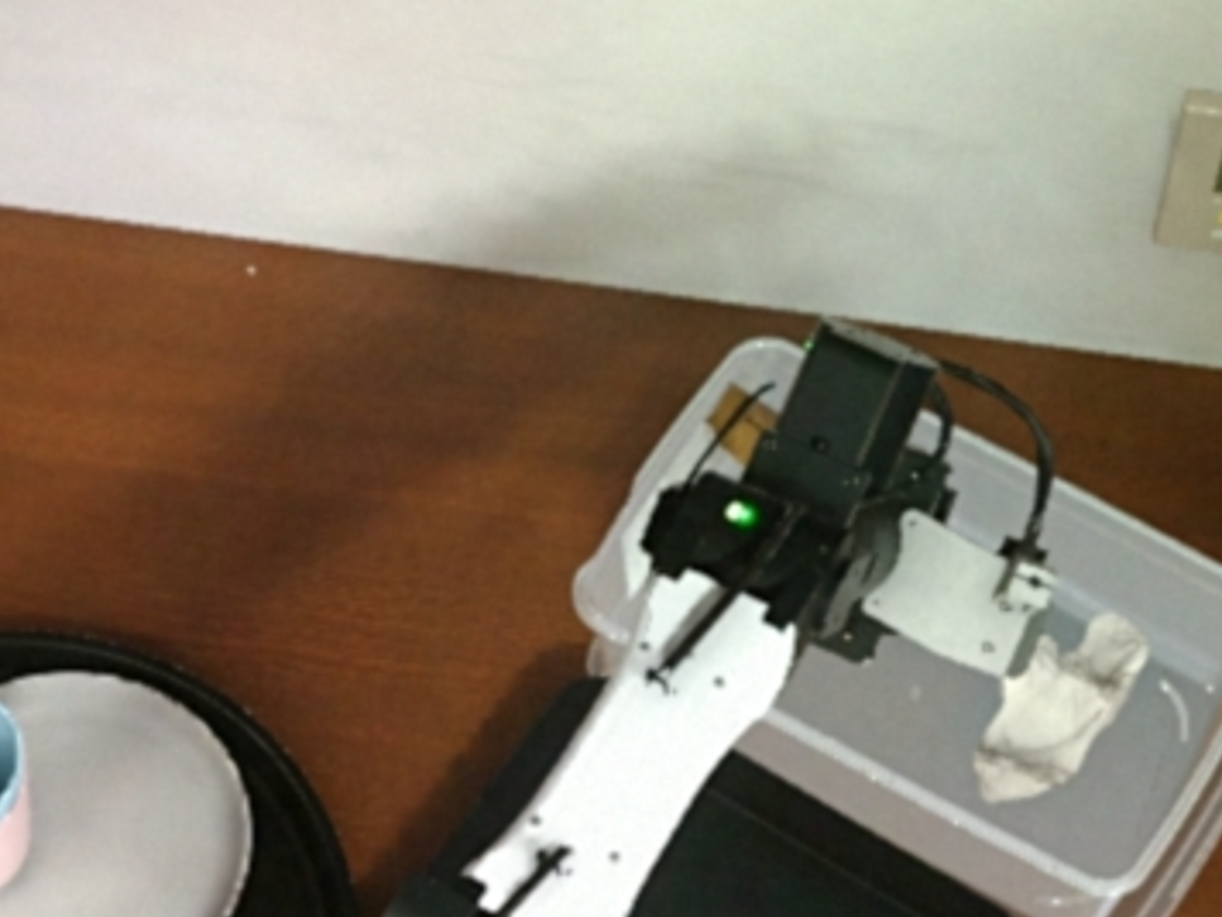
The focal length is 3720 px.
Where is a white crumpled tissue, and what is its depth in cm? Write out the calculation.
Pixel: (1034, 753)
Edges: (985, 799), (1115, 614)
Size in the image = √((1115 − 985)² + (799 − 614)²) = 226 px
Actual size ≈ 11.6 cm
Distance = focal length × actual size / size in the image = 3720 × 11.6 / 226 = 190.9 cm
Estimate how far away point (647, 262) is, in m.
2.005
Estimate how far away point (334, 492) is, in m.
1.944
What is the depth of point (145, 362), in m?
1.974
